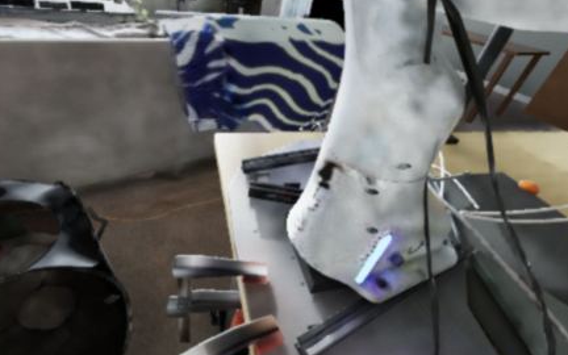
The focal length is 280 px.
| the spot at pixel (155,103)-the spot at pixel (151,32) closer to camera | The spot at pixel (151,32). |
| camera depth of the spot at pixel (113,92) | 95.5 centimeters. |
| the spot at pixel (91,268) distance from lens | 55.8 centimeters. |
